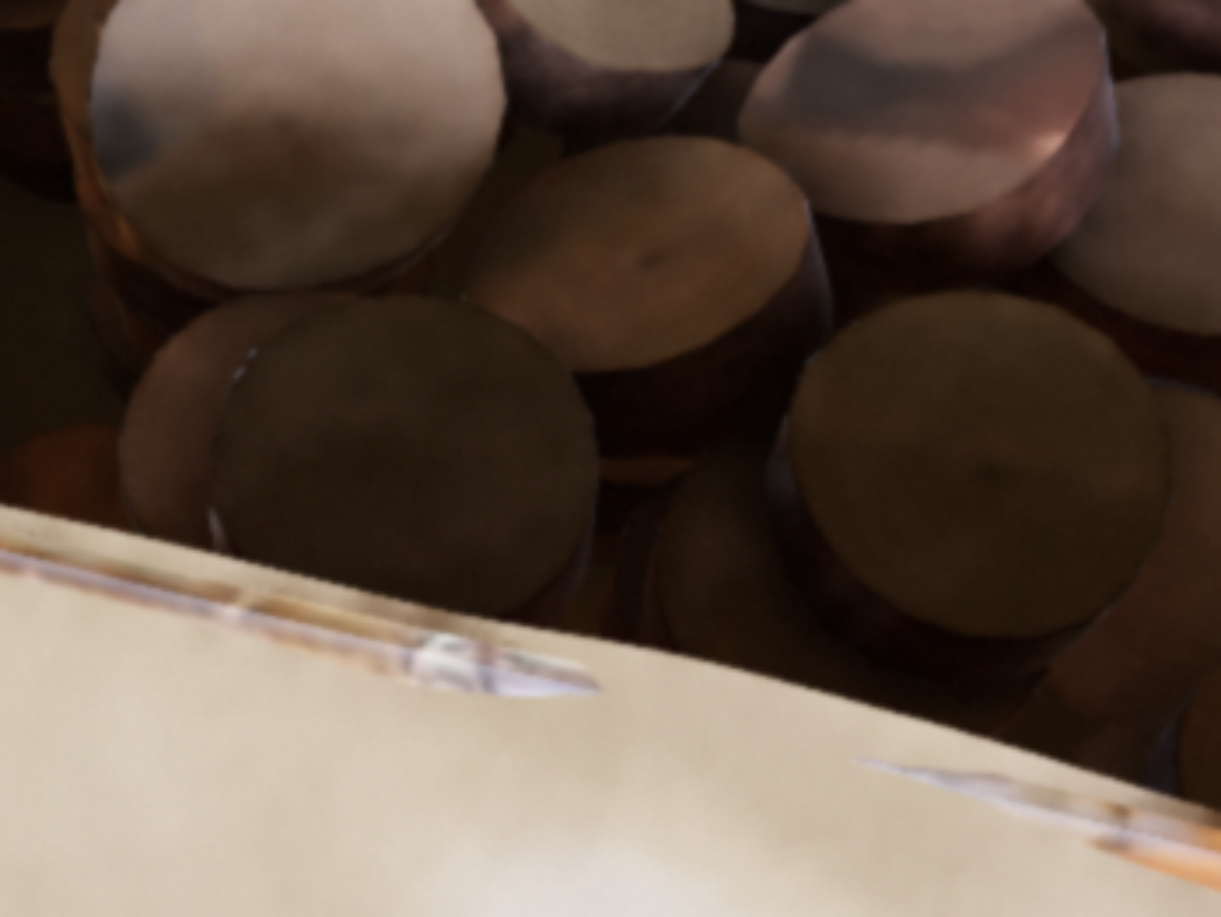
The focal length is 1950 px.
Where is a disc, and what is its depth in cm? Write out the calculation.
Pixel: (963, 505)
Edge pixels: (905, 675), (1030, 301)
Size in pixels = sqrt((1030 - 905)**2 + (675 - 301)**2) = 394 px
True size ~ 6.0 cm
Depth = focal length * true size / size in pixels = 1950 * 6.0 / 394 = 29.7 cm
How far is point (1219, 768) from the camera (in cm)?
28.1
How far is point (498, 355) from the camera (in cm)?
28.4
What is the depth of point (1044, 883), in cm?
19.3
